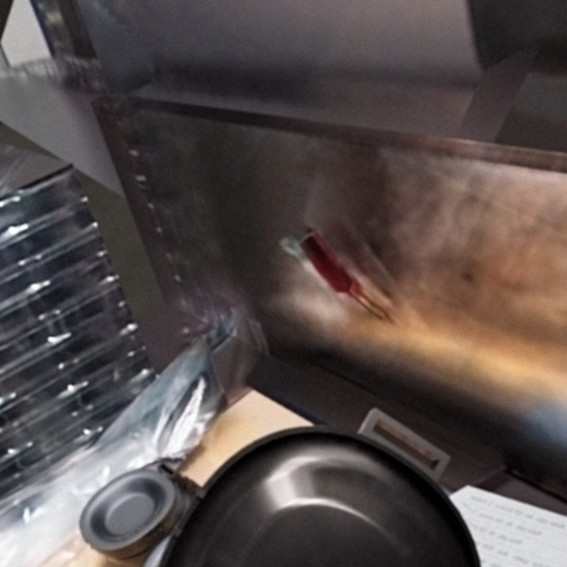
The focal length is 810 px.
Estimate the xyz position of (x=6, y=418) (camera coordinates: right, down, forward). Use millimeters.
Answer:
(-188, 90, 572)

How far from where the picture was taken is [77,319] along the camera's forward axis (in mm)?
583

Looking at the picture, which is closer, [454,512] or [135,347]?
[454,512]

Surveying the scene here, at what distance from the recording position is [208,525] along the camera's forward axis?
16.4cm

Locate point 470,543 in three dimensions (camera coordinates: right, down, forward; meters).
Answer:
(0.036, 0.050, 0.163)

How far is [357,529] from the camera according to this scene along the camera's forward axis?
0.519 ft

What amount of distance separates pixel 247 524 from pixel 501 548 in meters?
0.361

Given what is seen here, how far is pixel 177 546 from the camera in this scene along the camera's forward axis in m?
0.163

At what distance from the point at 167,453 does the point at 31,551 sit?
0.107m

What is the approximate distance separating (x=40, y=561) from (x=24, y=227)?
0.219m

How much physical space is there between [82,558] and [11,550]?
46mm

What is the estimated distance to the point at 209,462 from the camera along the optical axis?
0.615 metres

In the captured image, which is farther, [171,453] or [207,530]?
[171,453]

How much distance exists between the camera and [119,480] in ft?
1.851

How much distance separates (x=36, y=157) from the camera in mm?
592

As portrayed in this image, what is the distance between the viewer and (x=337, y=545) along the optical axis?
15.7 cm

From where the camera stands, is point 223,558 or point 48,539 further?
point 48,539
